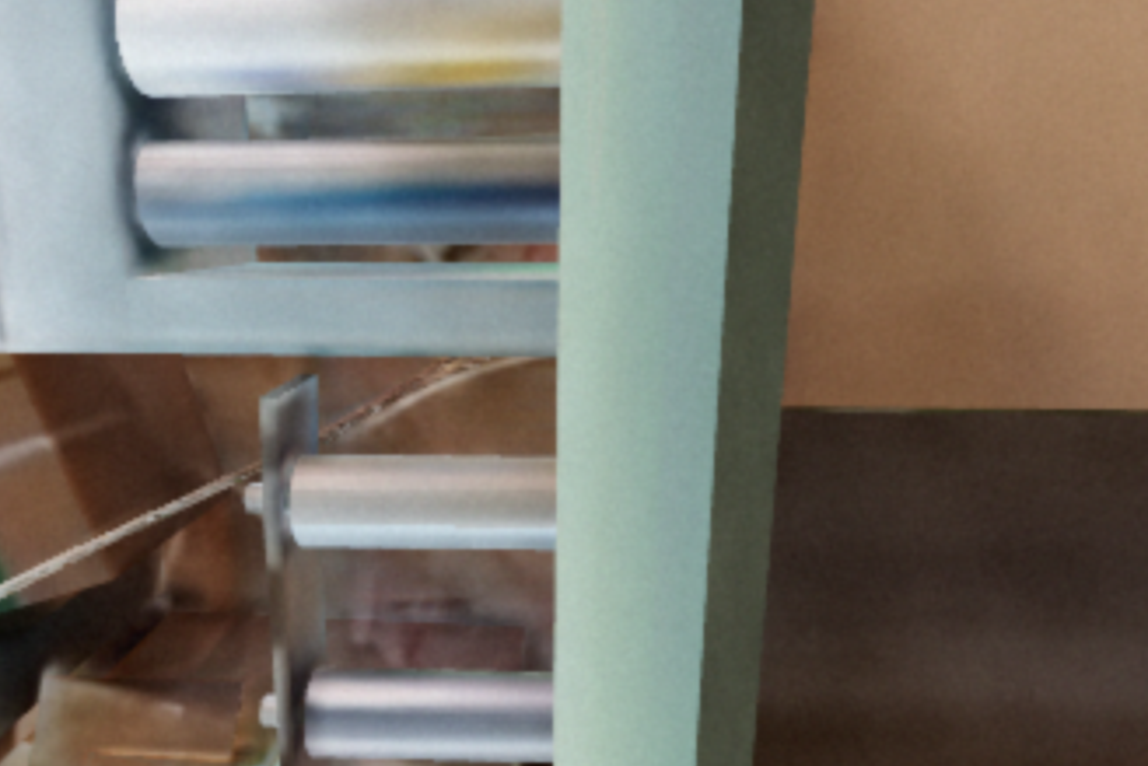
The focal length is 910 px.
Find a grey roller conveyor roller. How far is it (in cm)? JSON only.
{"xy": [330, 718], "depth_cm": 27.3}
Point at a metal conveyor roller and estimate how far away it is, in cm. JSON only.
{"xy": [358, 40], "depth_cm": 22.8}
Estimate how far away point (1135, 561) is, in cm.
14.8
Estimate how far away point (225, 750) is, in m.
0.799
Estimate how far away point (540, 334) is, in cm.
24.3
